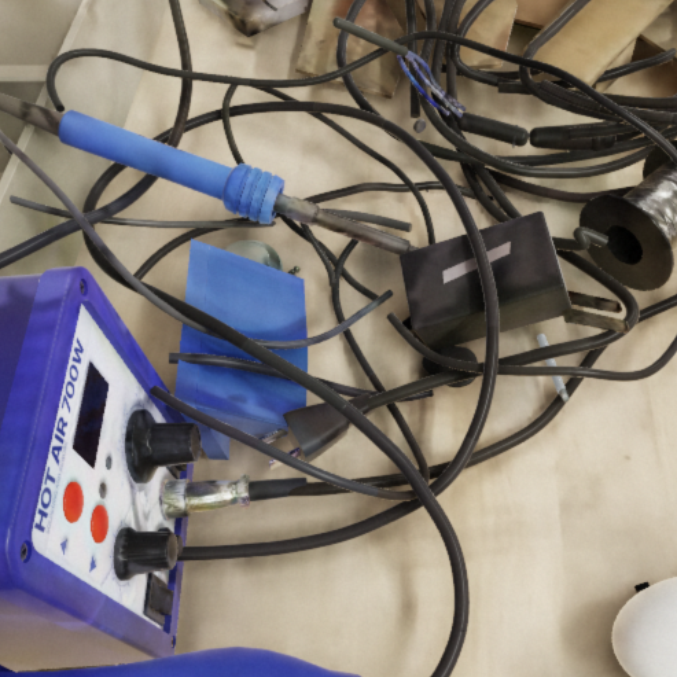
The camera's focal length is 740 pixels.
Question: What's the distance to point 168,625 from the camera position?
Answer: About 29.5 cm.

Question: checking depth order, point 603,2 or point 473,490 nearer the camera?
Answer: Point 473,490, I think.

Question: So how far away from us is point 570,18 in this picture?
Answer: That's 41.3 cm.

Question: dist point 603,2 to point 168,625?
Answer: Roughly 40.2 cm in a straight line.

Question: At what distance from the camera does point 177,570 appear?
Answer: 30.8 cm from the camera.

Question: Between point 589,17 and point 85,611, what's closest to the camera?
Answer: Point 85,611 is nearer the lens.

